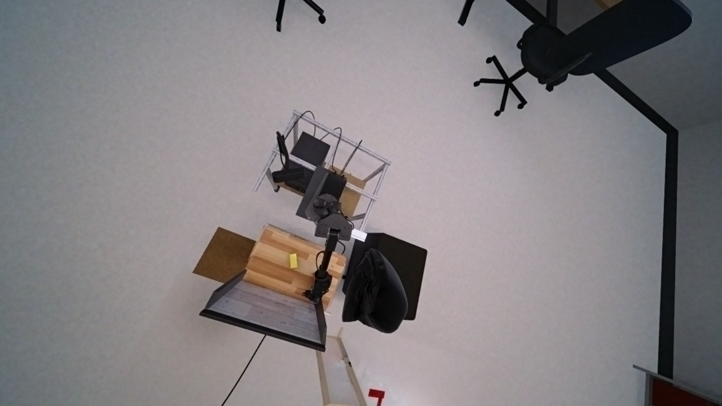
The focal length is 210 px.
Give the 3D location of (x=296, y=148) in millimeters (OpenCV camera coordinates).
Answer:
(-328, -279, 1089)

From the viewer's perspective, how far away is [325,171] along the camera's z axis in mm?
986

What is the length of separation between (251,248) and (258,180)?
0.651 m

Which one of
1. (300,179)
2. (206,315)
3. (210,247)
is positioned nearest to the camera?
(206,315)

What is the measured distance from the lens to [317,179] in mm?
972

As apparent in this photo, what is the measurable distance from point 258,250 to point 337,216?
52.1cm

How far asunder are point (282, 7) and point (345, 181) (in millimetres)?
1554

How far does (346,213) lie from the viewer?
1.426 meters

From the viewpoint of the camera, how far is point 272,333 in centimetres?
56.3

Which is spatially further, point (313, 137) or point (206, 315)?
point (313, 137)

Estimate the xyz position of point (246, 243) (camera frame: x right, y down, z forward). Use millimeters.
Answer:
(-741, 265, 1381)

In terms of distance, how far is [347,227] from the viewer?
608 mm

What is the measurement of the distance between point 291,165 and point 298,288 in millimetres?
588

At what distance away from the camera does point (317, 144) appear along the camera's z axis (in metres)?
1.123

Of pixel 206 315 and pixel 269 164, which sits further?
pixel 269 164

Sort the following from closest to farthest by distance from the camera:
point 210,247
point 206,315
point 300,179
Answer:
1. point 206,315
2. point 300,179
3. point 210,247

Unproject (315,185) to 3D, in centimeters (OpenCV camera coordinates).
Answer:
(-20.6, -8.1, 96.6)

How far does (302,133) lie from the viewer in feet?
3.633

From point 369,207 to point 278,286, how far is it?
0.543m

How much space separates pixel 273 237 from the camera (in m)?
0.942

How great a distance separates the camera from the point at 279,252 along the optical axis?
0.941 meters

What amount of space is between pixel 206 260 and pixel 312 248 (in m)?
0.804

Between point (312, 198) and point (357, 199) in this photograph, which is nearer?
point (312, 198)
